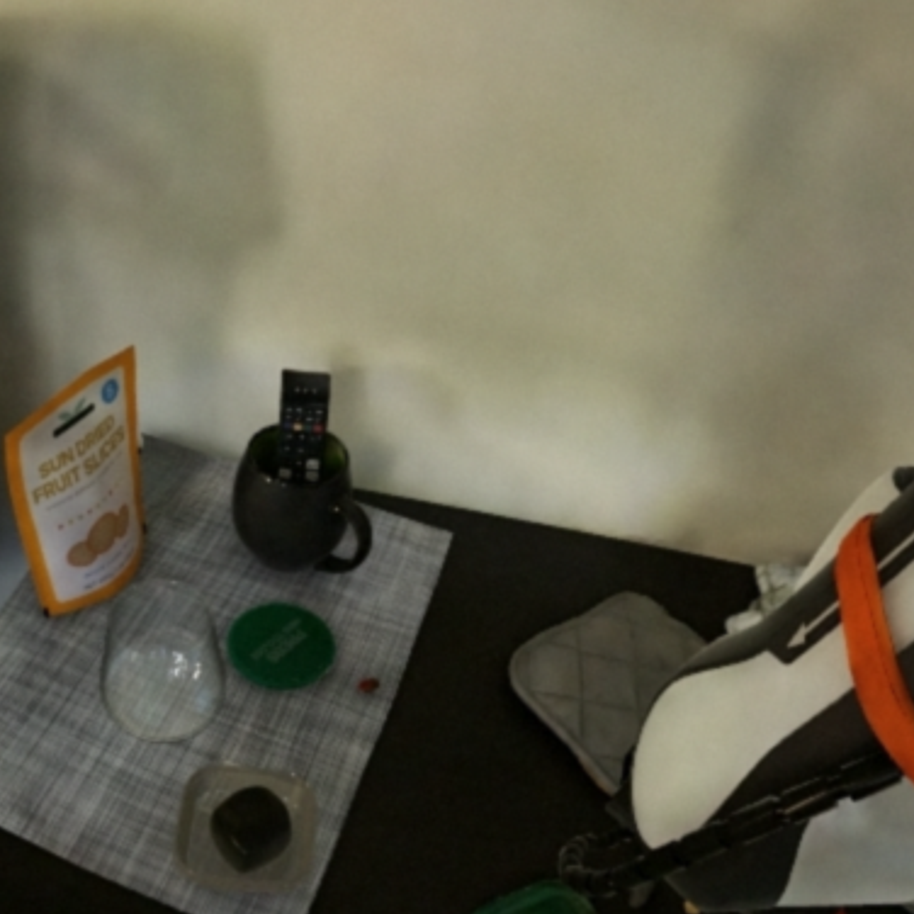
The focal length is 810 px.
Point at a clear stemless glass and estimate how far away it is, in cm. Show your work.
Pixel: (176, 701)
Edge pixels: (162, 579), (162, 743)
Span in pixels = 743 - 579 = 164 px
True span: about 11.2 cm
Depth = focal length * true span / span in pixels = 810 * 11.2 / 164 = 55.3 cm
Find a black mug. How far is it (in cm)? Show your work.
Pixel: (261, 506)
Edge pixels: (230, 498), (351, 498)
Span in pixels = 351 - 230 = 121 px
True span: about 10.2 cm
Depth = focal length * true span / span in pixels = 810 * 10.2 / 121 = 68.3 cm
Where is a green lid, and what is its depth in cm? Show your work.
Pixel: (302, 638)
Edge pixels: (226, 646), (335, 646)
Span in pixels = 335 - 226 = 109 px
True span: about 8.8 cm
Depth = focal length * true span / span in pixels = 810 * 8.8 / 109 = 65.4 cm
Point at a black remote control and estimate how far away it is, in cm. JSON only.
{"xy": [307, 416], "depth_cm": 66.0}
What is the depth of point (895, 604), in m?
0.17
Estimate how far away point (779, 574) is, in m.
0.79
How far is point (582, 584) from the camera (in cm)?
77.0
